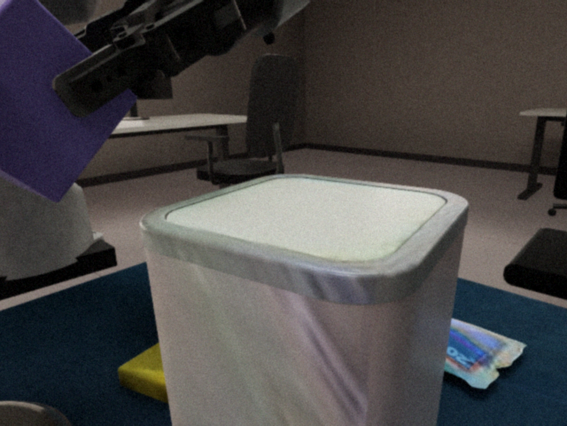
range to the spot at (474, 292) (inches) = 18.6
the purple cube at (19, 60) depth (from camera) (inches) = 7.7
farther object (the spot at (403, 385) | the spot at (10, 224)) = spot at (10, 224)
